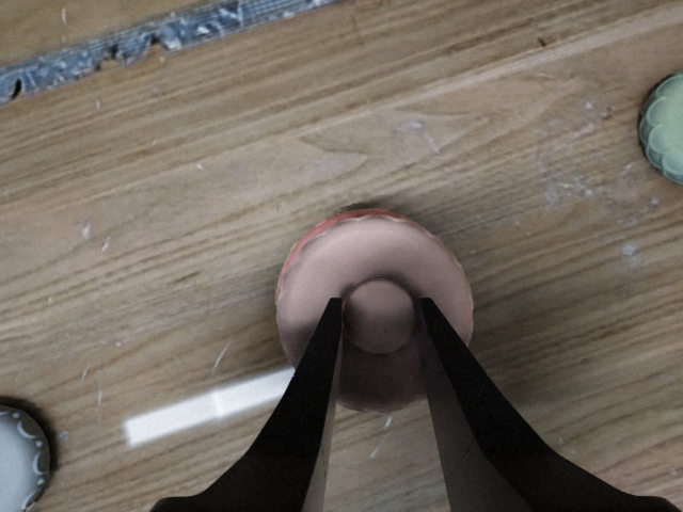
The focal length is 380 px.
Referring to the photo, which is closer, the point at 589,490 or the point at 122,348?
the point at 589,490

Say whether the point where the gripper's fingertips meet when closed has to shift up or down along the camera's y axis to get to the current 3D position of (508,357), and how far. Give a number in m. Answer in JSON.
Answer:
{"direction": "down", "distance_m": 0.038}

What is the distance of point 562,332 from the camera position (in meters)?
0.210

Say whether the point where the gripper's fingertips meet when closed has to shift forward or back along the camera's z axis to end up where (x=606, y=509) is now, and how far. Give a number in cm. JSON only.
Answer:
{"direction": "back", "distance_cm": 6.9}

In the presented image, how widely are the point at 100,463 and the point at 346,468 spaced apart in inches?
5.19

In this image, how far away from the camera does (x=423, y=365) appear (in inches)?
4.98

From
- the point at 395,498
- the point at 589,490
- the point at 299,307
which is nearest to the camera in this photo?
the point at 589,490

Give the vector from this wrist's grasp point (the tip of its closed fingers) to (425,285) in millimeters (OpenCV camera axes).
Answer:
(20, -7, 7)

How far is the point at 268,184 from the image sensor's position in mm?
213

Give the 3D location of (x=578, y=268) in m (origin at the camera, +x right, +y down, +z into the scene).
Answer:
(0.131, 0.007, 0.212)

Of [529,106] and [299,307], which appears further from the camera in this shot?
[529,106]

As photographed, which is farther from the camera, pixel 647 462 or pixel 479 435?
pixel 647 462

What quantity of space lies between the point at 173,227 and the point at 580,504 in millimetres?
207

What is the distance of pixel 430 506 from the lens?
205mm

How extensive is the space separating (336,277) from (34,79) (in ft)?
0.708

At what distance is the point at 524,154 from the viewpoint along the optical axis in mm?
215

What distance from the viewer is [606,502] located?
0.223 feet

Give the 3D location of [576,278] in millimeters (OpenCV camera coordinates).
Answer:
(130, 13, 211)

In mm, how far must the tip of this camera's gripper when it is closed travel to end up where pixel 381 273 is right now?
14

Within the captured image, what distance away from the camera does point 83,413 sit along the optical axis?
8.13 inches

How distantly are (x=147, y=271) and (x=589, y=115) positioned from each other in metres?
0.262

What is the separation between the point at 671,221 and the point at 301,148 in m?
0.211

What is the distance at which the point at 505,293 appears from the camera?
211 millimetres

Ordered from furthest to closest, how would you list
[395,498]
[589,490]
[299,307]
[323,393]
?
[395,498]
[299,307]
[323,393]
[589,490]

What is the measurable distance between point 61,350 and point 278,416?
180mm

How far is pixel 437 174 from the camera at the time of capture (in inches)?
8.42

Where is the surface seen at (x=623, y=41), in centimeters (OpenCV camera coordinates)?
(16.1, -12.3, 21.8)
